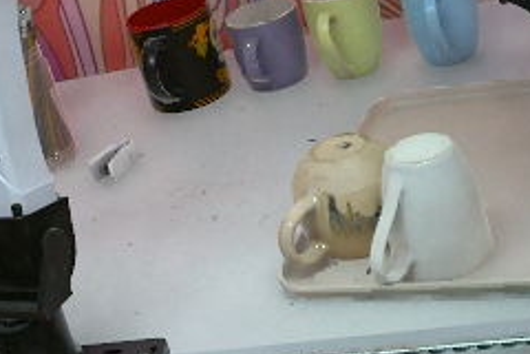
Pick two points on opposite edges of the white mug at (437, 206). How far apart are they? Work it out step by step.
Real span ≈ 8.2 cm
Endpoints: (382, 209), (483, 204)
Apparent span = √((483 − 382)² + (209 − 204)²) = 101 px
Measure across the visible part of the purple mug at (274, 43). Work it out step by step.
Real span ≈ 8.3 cm
Endpoints: (234, 54), (304, 35)
Apparent span = √((304 − 234)² + (54 − 35)²) = 73 px
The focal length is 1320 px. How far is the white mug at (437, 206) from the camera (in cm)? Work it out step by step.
Distance = focal length × real span / apparent span = 1320 × 8.2 / 101 = 107.2 cm
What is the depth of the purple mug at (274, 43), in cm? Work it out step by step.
Distance = focal length × real span / apparent span = 1320 × 8.3 / 73 = 150.1 cm
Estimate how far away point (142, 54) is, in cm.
150.9
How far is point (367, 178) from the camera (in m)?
1.107
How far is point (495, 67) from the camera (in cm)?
141.8
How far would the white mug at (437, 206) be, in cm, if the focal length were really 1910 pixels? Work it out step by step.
Distance = focal length × real span / apparent span = 1910 × 8.2 / 101 = 155.1 cm
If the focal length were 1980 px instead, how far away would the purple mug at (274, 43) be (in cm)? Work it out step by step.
Distance = focal length × real span / apparent span = 1980 × 8.3 / 73 = 225.1 cm
